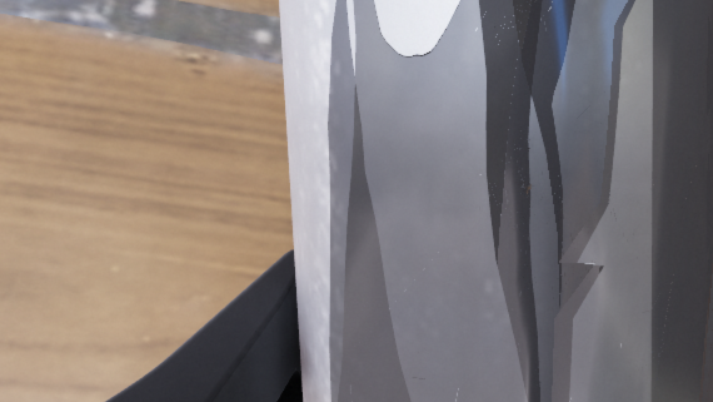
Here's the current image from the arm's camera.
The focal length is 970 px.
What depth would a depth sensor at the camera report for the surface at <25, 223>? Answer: Around 28.9 centimeters
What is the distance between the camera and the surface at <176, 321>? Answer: Around 28.2 centimeters
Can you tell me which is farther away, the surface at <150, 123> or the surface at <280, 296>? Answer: The surface at <150, 123>
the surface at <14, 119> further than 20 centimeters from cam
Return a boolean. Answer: True
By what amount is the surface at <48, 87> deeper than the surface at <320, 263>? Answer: Around 20.9 centimeters
